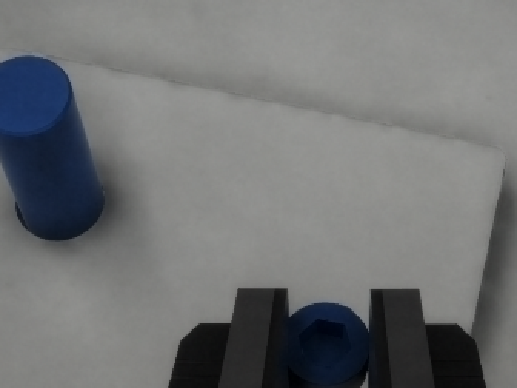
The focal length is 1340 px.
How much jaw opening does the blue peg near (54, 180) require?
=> 16 millimetres
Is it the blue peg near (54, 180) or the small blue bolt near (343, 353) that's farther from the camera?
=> the blue peg
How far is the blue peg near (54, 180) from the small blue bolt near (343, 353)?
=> 74 millimetres
